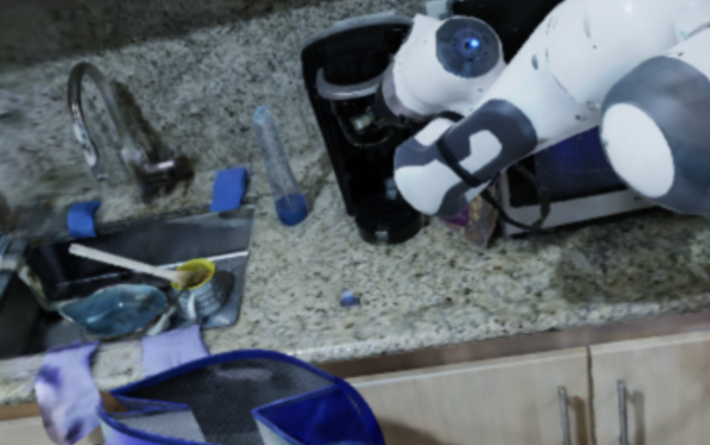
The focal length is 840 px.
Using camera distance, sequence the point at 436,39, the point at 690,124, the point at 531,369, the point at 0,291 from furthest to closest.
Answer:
the point at 0,291 → the point at 531,369 → the point at 436,39 → the point at 690,124

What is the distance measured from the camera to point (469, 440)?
1456 millimetres

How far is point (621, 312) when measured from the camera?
123.8 centimetres

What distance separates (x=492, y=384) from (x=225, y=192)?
2.184 ft

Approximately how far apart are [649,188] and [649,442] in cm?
101.1

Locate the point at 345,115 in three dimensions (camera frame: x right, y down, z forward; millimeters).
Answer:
(-16, -168, 1332)

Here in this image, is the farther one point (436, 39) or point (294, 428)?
point (294, 428)

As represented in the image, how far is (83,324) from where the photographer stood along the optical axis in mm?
1657

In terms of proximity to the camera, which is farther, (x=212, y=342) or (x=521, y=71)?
(x=212, y=342)

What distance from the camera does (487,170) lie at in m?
0.820

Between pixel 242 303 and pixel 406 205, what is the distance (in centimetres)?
33.6

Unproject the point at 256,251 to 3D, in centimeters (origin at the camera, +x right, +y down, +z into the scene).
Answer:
(-18.2, 5.3, 153.2)

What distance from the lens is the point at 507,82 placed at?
0.759m

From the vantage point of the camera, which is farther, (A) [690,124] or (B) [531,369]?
(B) [531,369]

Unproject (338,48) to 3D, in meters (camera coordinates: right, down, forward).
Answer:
(-0.027, -0.285, 1.389)

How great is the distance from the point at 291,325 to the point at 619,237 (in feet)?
1.767

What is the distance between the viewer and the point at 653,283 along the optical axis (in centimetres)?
125.9

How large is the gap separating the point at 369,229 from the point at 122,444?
593mm

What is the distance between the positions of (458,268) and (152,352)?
20.56 inches

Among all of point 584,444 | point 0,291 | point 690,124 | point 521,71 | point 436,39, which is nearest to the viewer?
point 690,124

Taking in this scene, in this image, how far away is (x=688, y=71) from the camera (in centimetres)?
54.6

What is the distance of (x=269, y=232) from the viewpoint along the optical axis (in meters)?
1.570

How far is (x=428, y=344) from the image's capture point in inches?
50.26
